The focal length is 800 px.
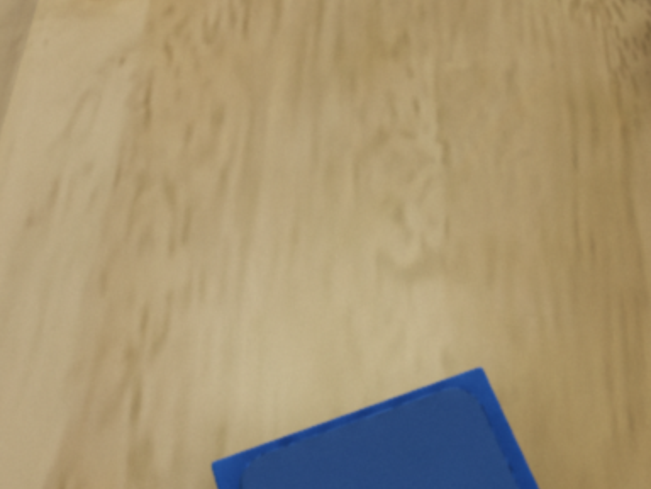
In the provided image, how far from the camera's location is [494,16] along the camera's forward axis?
173mm

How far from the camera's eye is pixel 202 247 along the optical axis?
149 mm

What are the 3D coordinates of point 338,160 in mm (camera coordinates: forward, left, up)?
(157, -3, 15)

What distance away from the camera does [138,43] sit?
0.180 metres

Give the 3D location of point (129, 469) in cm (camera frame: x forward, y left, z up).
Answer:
(12.6, 3.1, -3.7)

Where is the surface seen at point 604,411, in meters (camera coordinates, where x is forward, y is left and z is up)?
(0.123, -0.045, -0.027)

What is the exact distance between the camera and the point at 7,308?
146mm

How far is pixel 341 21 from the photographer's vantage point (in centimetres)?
17.7

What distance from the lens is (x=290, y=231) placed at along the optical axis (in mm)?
149

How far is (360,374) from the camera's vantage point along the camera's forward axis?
0.131m

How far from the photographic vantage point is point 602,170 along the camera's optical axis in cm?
14.9

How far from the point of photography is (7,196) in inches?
6.32
